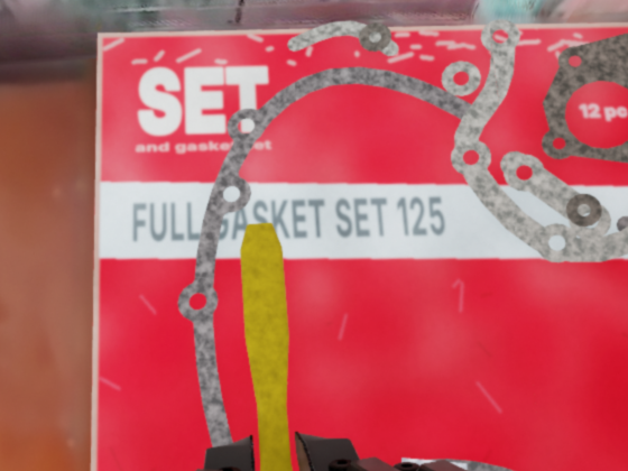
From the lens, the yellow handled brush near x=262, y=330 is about 23.2 cm away.
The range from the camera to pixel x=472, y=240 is 30.0 cm.
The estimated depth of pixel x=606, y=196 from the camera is 31.0 cm.
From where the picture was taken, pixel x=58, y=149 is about 30.3 cm away.
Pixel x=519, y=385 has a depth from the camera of 28.5 cm.
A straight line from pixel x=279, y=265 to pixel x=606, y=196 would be 14.0 cm long.
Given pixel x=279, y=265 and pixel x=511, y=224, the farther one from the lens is pixel x=511, y=224.
